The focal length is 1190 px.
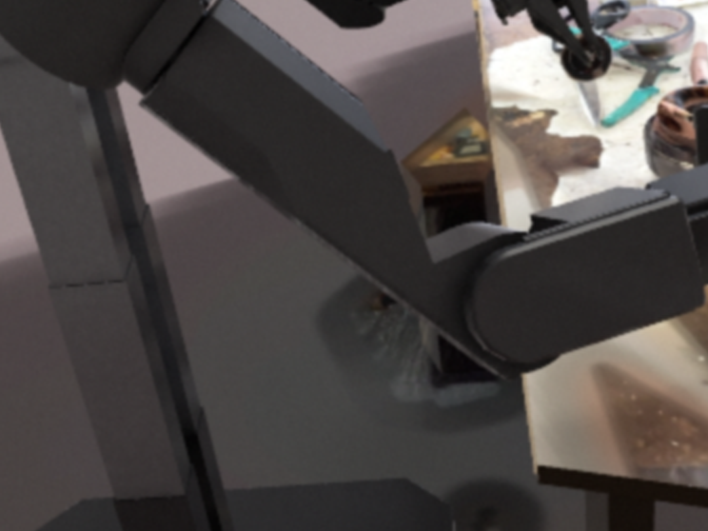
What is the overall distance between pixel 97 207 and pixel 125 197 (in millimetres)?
104

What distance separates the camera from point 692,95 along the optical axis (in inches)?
48.73

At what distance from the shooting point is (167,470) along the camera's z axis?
3.981 feet

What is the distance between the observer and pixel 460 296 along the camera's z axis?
83.1 cm

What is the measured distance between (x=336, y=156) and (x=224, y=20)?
116 mm

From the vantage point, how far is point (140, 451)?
3.935 ft

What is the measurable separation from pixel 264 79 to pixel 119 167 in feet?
1.258

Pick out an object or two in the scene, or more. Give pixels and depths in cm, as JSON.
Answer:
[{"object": "teal handled wire cutter", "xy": [650, 81], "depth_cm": 141.7}]

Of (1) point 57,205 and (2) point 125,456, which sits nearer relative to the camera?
(1) point 57,205

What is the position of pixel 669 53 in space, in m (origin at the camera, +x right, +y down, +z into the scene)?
(0.378, -0.256, 1.484)

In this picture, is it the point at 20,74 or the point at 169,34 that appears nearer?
the point at 169,34

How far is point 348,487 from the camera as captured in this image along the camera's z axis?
1713 mm

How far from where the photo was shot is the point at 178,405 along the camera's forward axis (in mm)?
1287

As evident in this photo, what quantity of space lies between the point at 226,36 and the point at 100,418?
531 mm

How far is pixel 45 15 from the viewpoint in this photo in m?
0.739

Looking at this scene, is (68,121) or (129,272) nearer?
(68,121)

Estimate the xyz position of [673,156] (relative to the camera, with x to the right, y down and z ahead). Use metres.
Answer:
(0.308, -0.105, 1.193)

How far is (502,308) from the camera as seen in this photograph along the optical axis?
81.8 centimetres
